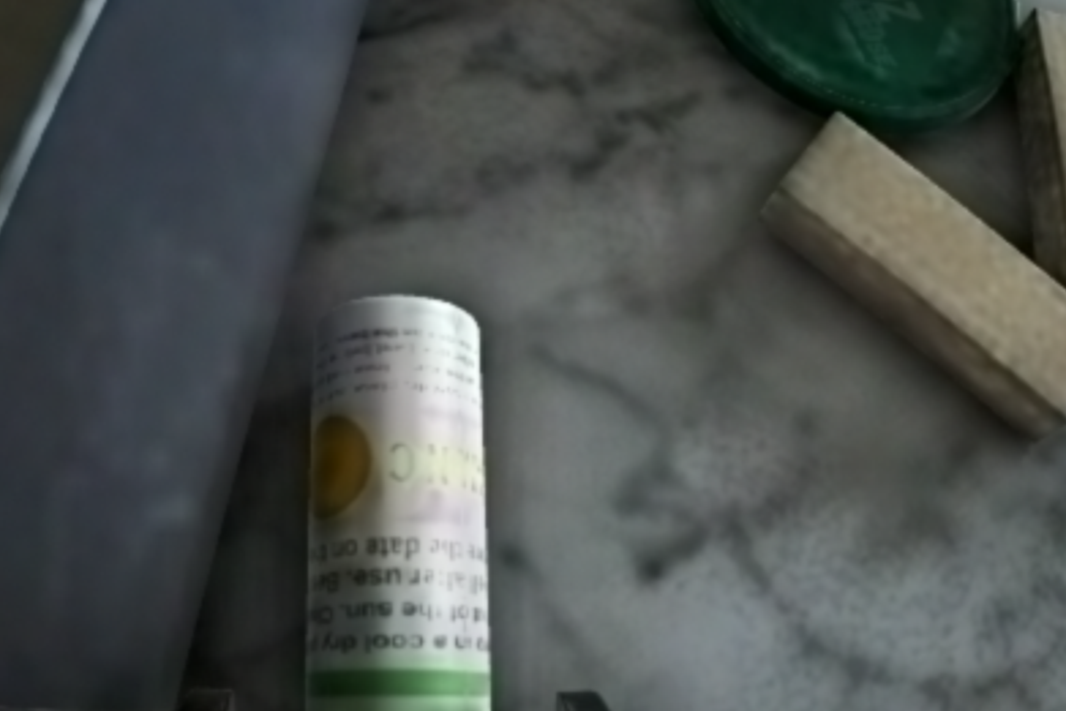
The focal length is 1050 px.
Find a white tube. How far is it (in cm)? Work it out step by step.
Location: (404, 360)
Edge pixels: (308, 525), (484, 525)
Span in pixels = 484 - 308 = 176 px
Physical span ~ 2.8 cm
Distance = focal length * physical span / span in pixels = 1050 * 2.8 / 176 = 16.7 cm
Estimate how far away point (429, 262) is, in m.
0.203
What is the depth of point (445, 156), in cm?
21.4
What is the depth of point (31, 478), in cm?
9.1
